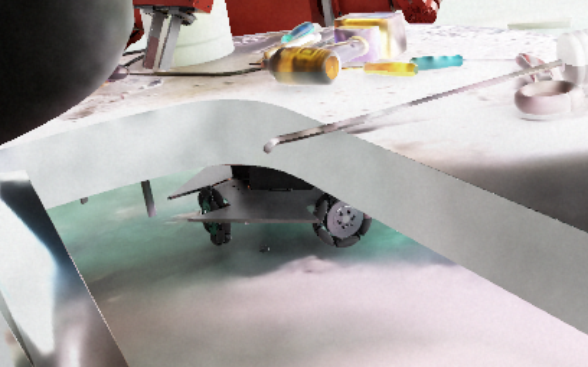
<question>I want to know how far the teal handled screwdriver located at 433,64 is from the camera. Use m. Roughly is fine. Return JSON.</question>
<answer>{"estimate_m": 1.4}</answer>
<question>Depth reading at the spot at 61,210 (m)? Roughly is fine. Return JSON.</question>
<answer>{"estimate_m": 2.7}</answer>
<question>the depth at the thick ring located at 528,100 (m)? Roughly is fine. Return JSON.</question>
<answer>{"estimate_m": 1.1}</answer>
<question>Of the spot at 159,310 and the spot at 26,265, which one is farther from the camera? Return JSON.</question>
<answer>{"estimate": "spot at 159,310"}</answer>
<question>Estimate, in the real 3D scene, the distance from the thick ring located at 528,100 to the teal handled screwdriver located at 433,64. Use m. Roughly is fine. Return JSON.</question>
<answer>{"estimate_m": 0.3}</answer>
